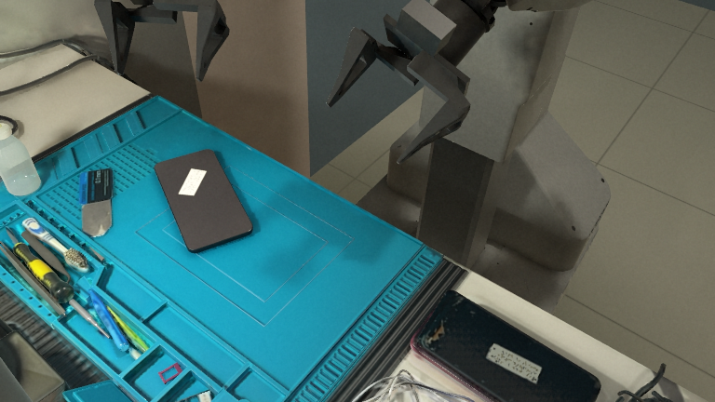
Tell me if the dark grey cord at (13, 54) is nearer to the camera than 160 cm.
Yes.
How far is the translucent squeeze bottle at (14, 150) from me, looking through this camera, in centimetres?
64.0 cm.
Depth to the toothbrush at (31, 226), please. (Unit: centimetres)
63.6 cm.
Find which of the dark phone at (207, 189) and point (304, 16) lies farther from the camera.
Point (304, 16).
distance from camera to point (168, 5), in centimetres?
64.1 cm.
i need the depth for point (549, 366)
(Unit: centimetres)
53.4 cm.
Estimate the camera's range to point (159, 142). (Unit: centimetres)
75.9 cm.
